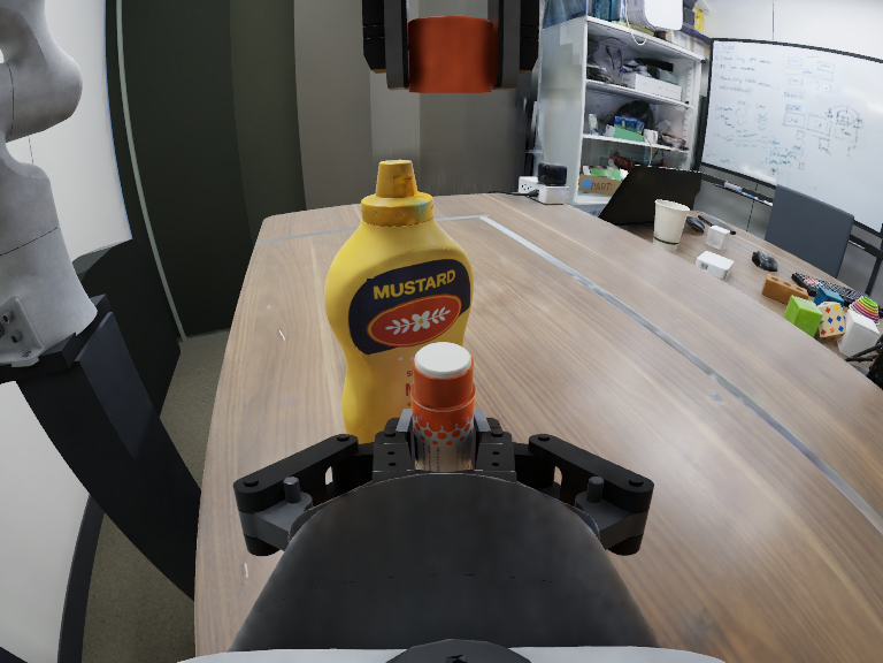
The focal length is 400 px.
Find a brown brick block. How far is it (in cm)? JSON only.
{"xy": [780, 286], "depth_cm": 61.1}
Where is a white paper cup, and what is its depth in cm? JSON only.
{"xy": [667, 236], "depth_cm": 81.6}
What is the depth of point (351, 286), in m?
0.21
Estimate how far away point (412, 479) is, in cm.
6.8
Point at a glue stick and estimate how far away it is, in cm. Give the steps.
Position in the image: (448, 397)
Endpoints: (411, 406), (474, 406)
Span in the image = 474 - 411 = 63 px
True span ~ 2.6 cm
Distance from the camera = focal length * true span / span in the image = 400 * 2.6 / 63 = 16.5 cm
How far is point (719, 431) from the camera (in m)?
0.28
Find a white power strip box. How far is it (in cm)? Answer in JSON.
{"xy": [557, 191], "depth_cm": 91.6}
